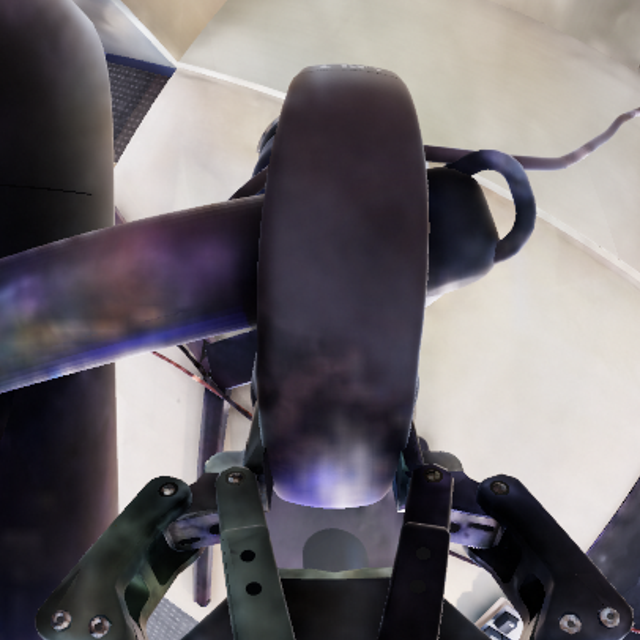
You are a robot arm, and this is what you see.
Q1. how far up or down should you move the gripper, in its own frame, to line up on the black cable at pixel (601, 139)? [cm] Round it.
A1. Go 11 cm up.

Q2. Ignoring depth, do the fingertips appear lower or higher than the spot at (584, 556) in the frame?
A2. The fingertips are higher in the frame.

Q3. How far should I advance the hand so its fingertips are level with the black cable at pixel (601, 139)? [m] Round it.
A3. Roughly 0.10 m.

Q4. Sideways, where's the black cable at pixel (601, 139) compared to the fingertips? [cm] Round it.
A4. 15 cm to the right, more or less.

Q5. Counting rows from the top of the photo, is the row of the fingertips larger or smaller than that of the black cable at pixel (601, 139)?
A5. The row number is larger for the fingertips.

